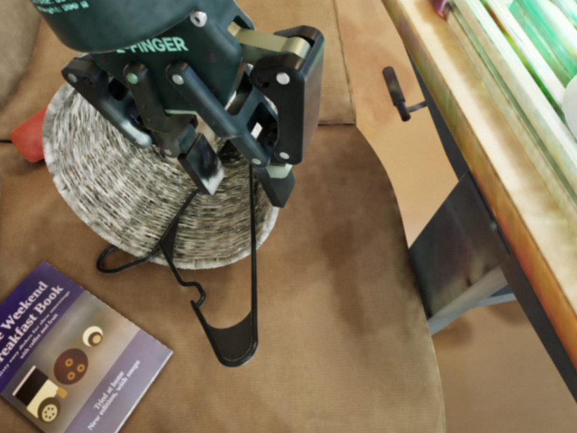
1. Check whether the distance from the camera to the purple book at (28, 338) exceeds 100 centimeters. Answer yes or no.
no
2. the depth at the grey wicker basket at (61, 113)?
47.0 centimeters
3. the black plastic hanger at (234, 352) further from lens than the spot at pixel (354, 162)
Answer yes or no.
no
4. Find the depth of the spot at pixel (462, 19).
47.5 centimeters
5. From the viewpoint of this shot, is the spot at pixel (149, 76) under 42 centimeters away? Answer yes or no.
yes
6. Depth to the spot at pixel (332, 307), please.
59.0 centimeters
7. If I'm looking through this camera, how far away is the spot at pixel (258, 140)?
22.1 centimeters
